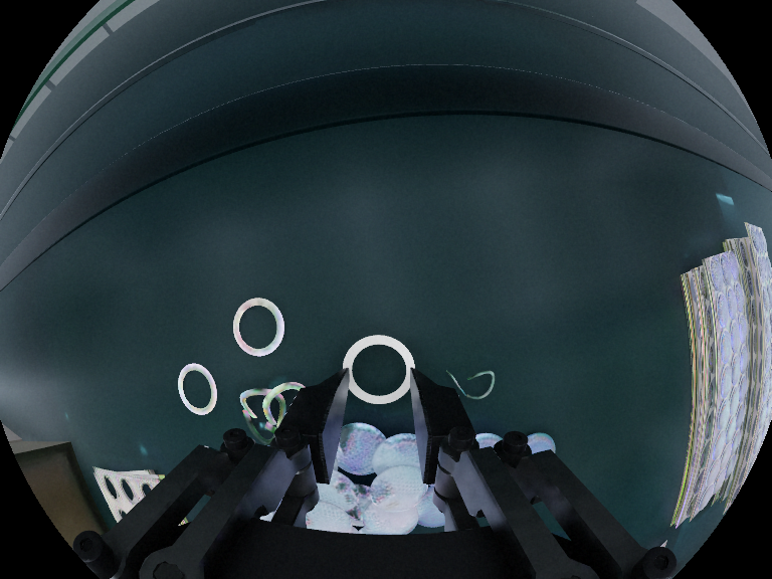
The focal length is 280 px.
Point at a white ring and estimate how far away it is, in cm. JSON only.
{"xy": [371, 398], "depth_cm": 12.4}
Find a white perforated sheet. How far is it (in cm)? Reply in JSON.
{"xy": [137, 486], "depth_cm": 11.8}
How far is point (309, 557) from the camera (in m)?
0.03
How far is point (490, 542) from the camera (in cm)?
3.1
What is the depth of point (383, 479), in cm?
12.1
